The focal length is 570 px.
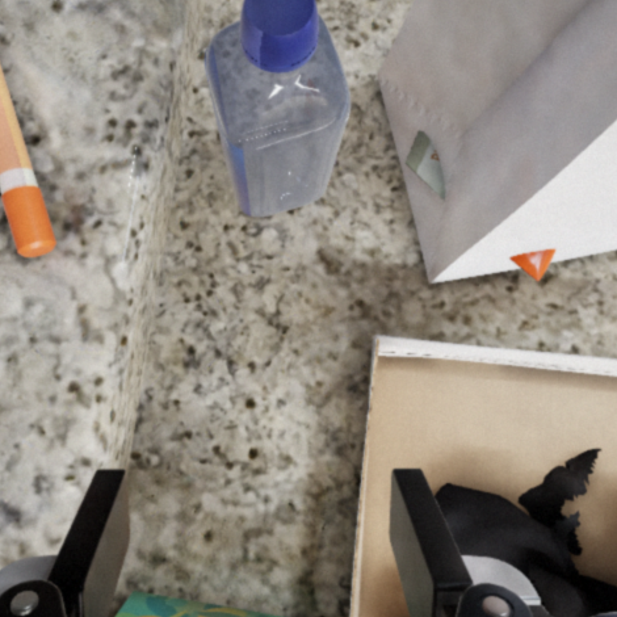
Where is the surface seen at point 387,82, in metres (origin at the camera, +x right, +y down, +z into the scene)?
(0.053, -0.152, 0.372)

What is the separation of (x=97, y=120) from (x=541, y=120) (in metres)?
0.194

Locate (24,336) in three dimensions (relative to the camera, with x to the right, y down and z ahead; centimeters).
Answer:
(-12.7, 1.2, 24.7)

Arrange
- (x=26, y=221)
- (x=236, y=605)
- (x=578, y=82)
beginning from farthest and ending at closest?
(x=236, y=605) > (x=26, y=221) > (x=578, y=82)

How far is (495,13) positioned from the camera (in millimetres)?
247

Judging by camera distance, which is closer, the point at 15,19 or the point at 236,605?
the point at 15,19

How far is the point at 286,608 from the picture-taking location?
35.9 cm

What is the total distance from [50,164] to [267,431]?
0.671 feet

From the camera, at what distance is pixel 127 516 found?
142mm

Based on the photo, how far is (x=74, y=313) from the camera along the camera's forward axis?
249 millimetres

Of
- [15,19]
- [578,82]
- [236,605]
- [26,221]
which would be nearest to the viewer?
[578,82]

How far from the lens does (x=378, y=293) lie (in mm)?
376

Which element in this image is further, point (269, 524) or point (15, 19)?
point (269, 524)

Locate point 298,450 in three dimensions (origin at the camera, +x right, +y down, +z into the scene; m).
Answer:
(-0.007, 0.086, 0.366)

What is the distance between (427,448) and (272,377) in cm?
10.3

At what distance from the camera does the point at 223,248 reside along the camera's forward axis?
0.372 meters

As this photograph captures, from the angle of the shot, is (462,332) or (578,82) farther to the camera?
(462,332)

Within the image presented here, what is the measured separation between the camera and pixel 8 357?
0.807 feet

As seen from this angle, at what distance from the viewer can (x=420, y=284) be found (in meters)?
0.378

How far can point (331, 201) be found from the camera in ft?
1.244

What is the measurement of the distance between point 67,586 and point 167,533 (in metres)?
0.271

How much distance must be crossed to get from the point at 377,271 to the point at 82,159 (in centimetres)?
19.9

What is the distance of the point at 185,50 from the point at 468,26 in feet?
0.576
